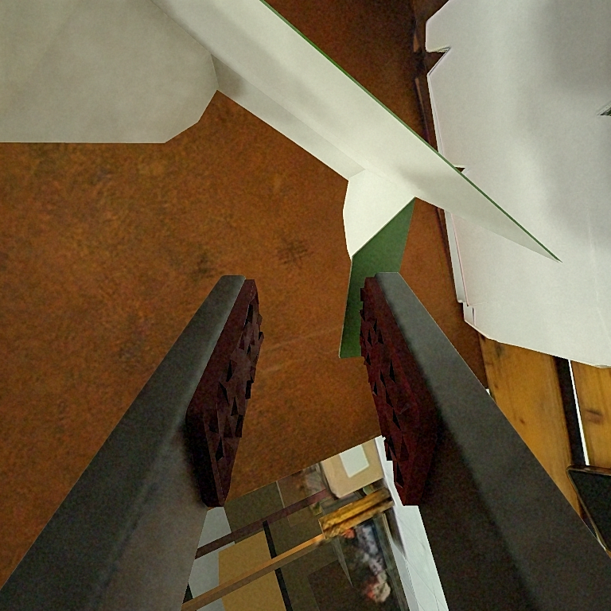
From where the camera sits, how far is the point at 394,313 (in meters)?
0.06

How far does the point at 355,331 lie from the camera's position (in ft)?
0.27

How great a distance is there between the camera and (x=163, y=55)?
0.12 metres

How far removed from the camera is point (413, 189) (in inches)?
3.39

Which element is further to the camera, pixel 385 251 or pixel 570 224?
pixel 570 224

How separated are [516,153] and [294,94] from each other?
288 millimetres

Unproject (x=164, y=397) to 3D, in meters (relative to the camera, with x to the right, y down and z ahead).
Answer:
(-0.016, 0.010, 0.038)

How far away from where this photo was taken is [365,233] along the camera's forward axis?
0.16 metres

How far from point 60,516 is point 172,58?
149 mm

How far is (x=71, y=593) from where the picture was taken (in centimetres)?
2.2

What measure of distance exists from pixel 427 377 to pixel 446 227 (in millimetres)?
386

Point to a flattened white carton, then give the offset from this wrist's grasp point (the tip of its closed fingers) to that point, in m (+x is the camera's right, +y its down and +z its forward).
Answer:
(452, 239), offset (0.166, -0.076, 0.306)

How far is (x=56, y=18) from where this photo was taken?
0.07m

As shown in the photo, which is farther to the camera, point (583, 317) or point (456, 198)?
point (583, 317)

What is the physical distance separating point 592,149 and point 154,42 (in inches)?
10.93

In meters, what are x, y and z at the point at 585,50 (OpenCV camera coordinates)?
(0.184, -0.167, 0.220)

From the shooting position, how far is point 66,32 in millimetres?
75

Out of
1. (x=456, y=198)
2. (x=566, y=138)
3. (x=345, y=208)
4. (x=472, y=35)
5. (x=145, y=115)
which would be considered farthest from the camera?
(x=472, y=35)
